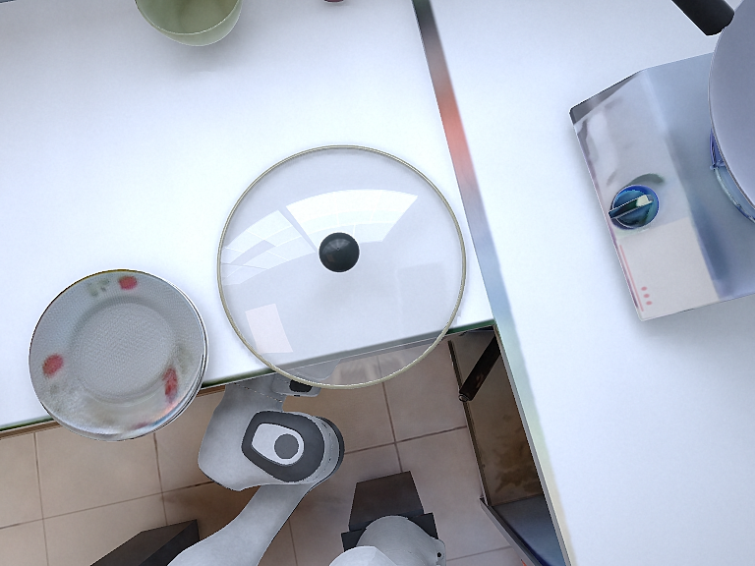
**Question:** What's the large glass lid's width? (Unit: centimeters)
**Answer:** 31.7

**Question:** How broad is the plate @ (108, 378)? (Unit: centimeters)
**Answer:** 20.4

**Question:** Can you tell how far the plate @ (108, 378) is from the camera? (Unit: centimeters)
**Answer:** 65.7

